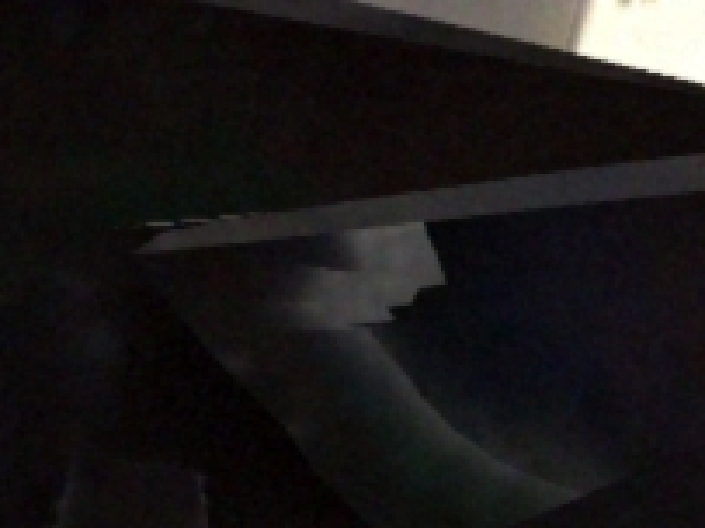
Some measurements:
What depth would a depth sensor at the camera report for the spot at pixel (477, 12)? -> 54 centimetres.
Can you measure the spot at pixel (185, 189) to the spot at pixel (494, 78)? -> 3 centimetres.
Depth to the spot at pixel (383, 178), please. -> 17 centimetres.
